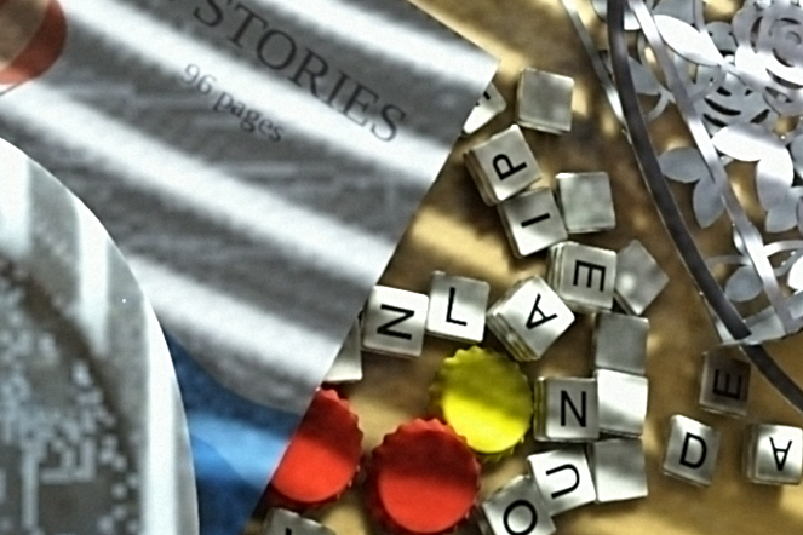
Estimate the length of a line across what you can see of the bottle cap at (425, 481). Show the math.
Actual size ≈ 3.3 cm
Endpoints: (363, 481), (479, 481)
Size in the image = 479 - 363 = 116 px
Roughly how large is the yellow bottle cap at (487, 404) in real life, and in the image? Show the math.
Actual size ≈ 3.2 cm
Endpoints: (443, 364), (523, 436)
Size in the image = √((523 - 443)² + (436 - 364)²) = 108 px
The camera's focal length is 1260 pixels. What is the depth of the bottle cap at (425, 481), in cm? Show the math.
Distance = focal length × actual size / size in the image = 1260 × 3.3 / 116 = 35.8 cm
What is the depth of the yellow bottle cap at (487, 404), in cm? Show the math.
Distance = focal length × actual size / size in the image = 1260 × 3.2 / 108 = 37.3 cm
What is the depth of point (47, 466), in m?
0.25
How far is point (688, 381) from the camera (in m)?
0.41
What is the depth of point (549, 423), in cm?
37.9
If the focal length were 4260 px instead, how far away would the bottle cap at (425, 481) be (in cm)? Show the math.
Distance = focal length × actual size / size in the image = 4260 × 3.3 / 116 = 121.2 cm
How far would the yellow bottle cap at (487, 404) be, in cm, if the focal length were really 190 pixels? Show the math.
Distance = focal length × actual size / size in the image = 190 × 3.2 / 108 = 5.6 cm
